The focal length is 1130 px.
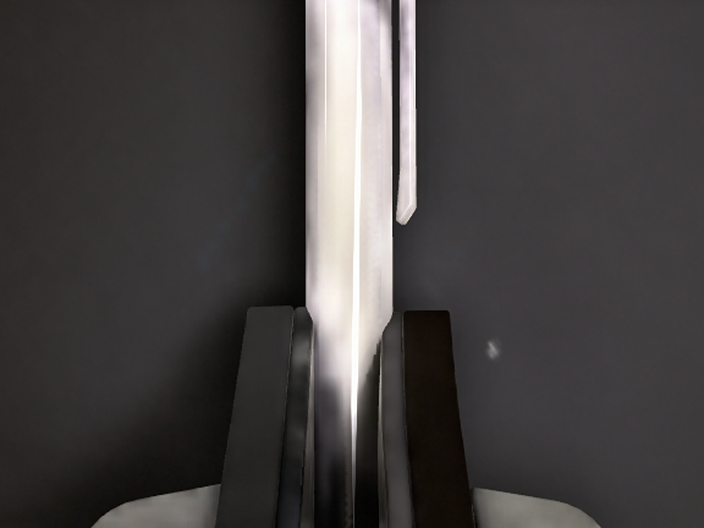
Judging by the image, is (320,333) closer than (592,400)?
Yes

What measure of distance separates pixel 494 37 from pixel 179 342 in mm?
55

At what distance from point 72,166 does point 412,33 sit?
0.05 m

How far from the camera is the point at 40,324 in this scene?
14.2 cm

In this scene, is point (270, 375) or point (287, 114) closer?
point (270, 375)

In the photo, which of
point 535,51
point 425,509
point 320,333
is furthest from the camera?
point 535,51

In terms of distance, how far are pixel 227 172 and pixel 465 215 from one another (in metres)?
0.03

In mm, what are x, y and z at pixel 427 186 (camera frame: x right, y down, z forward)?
(9, -10, 141)

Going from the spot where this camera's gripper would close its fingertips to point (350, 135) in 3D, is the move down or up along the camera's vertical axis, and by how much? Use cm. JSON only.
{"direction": "up", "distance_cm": 2.7}

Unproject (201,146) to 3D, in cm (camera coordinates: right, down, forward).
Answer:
(-1.9, -1.5, 14.1)

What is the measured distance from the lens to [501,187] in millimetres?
141

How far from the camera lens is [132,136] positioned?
0.463 feet

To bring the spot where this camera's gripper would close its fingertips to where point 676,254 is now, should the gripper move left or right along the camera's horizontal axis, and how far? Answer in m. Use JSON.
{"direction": "right", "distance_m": 0.041}

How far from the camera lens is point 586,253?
0.14 m

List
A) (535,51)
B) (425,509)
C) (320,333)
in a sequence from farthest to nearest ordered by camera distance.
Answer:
(535,51) → (320,333) → (425,509)

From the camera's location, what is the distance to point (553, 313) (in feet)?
0.46

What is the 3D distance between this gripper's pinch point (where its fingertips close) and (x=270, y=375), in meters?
0.02

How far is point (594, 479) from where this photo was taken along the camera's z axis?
0.14 m

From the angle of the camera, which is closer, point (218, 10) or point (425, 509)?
point (425, 509)

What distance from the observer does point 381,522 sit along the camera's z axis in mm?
104

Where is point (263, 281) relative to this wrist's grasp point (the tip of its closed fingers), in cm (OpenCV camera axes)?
(-1.1, -1.2, 1.7)

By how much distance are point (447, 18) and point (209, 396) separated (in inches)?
2.19

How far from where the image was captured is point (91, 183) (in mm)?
141

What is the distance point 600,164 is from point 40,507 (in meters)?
0.08

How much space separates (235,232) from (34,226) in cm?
2.5

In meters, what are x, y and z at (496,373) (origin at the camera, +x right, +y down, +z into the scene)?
(0.018, 0.014, 0.141)

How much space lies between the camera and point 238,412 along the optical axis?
103 mm
